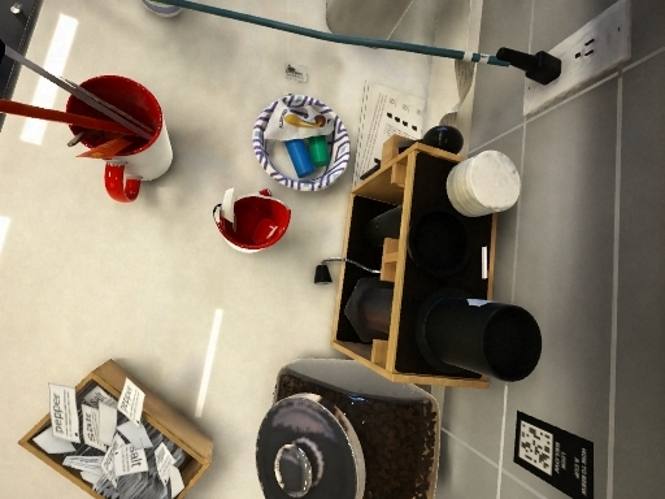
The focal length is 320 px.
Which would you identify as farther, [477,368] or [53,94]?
[53,94]

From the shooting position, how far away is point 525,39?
430 mm

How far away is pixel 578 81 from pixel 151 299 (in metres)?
0.569

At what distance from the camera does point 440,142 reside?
388 millimetres

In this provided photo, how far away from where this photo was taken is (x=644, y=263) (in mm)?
258

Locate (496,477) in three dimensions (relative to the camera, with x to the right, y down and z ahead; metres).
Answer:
(0.178, 0.247, 0.346)

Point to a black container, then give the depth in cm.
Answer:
[495, 347], 28.5 cm

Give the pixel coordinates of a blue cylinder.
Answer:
(301, 170)

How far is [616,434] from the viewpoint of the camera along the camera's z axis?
0.255m

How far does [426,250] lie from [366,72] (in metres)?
0.395

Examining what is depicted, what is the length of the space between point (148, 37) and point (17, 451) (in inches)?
22.18

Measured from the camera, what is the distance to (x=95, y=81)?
13.44 inches

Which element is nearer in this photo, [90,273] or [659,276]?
[659,276]

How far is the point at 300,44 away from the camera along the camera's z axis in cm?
53.8

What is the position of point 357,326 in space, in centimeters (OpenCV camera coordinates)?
(3.8, 11.6, 48.1)

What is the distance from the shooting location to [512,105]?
42.9 centimetres

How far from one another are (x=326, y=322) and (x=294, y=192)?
0.698 feet

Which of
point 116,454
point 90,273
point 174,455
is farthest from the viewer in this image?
point 90,273

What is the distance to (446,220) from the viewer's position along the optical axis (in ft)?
1.161

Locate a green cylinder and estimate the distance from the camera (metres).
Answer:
(321, 157), 0.496 metres
